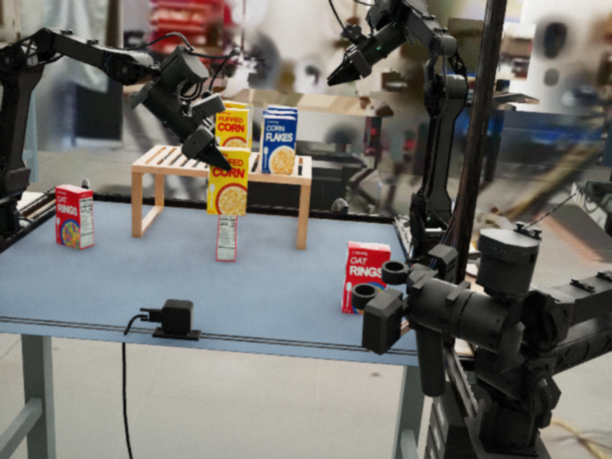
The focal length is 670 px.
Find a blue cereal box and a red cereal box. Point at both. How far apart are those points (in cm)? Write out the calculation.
Blue cereal box: at (273, 127), depth ≈ 146.9 cm
Red cereal box: at (70, 214), depth ≈ 141.6 cm
Gap in the image plane ≈ 46.7 cm
Depth gap = 146.9 − 141.6 = 5.3 cm
Total distance = √(gap in the image plane² + depth gap²) = √(46.7² + 5.3²) = 47.0 cm
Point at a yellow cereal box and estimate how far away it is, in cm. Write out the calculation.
Position in the image: (230, 199)
Edges: (226, 214), (229, 147)
Span in pixels = √((229 − 226)² + (214 − 147)²) = 67 px
Physical span ≈ 13.1 cm
Depth = focal length × physical span / span in pixels = 670 × 13.1 / 67 = 131.0 cm
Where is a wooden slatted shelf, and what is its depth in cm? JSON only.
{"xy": [153, 158], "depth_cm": 159.9}
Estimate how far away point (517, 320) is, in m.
0.735
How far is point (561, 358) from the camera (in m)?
0.815
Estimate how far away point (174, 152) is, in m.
1.643
